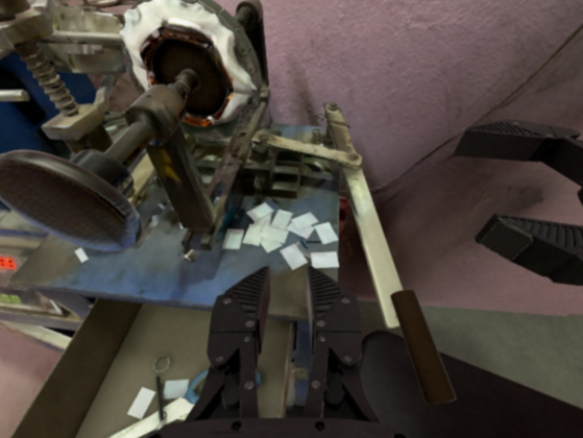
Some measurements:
> depth check: the surface at <472, 386> beyond the surface at <42, 147>?
Yes.
> Which of these is closer to the viewer: the surface at <504, 237> or the metal spindle at <46, 193>? Reply in plain English.
The metal spindle at <46, 193>, it seems.
> Give an estimate of the distance between the metal spindle at <46, 193> and the surface at <504, 237>. In centimetres, please. Reply in plain English.
The distance is about 24.4 centimetres.
> Estimate the distance between the camera and the surface at <227, 319>. In centimetres, please. Reply in plain English.
About 14.5 centimetres.
